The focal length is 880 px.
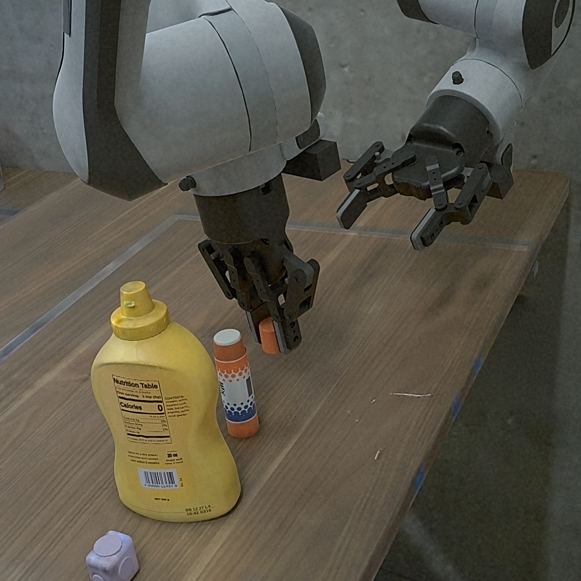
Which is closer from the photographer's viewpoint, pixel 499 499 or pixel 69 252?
pixel 69 252

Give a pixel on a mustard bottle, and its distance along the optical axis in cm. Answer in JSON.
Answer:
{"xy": [149, 400], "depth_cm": 62.7}

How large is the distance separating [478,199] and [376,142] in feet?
0.461

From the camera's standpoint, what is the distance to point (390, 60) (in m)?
1.229

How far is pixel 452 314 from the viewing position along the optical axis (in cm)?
90.4

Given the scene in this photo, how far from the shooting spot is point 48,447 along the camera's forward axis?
78.5cm

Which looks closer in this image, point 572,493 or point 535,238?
point 535,238

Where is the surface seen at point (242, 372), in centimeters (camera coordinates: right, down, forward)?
(-4.0, 6.8, 73.5)

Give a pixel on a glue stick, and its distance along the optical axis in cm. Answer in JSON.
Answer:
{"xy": [236, 418], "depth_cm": 75.4}

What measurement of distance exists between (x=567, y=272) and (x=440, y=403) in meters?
0.568

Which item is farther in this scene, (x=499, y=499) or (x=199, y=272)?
(x=499, y=499)

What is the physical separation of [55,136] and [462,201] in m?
0.968

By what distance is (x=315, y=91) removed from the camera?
22.94 inches

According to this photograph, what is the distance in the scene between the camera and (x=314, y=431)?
760 millimetres

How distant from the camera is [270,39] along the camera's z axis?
1.847 feet

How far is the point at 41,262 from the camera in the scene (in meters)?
1.136

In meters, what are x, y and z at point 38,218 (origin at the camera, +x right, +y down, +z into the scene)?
(-0.361, -0.103, 1.270)

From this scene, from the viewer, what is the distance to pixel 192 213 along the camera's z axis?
1.220m

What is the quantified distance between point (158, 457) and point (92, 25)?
1.055 ft
